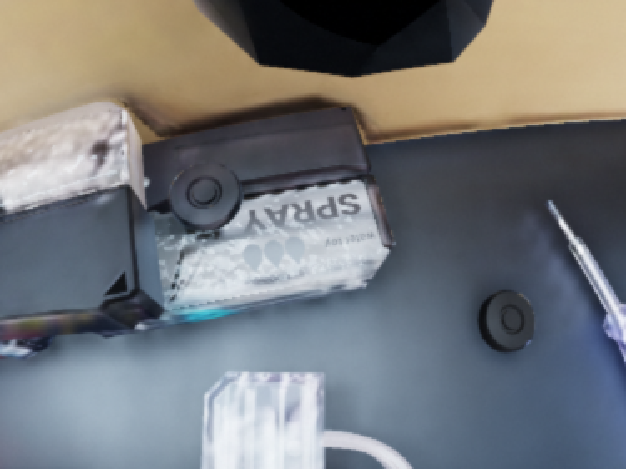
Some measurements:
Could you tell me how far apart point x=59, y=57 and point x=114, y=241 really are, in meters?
0.045 meters
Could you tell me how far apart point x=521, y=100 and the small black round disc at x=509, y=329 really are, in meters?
0.085 meters
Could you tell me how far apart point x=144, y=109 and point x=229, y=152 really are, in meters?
0.027 meters
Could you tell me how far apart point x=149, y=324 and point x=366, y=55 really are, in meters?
0.112 meters
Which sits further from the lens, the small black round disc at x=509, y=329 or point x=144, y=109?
The small black round disc at x=509, y=329
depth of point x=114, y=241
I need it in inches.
3.3 inches
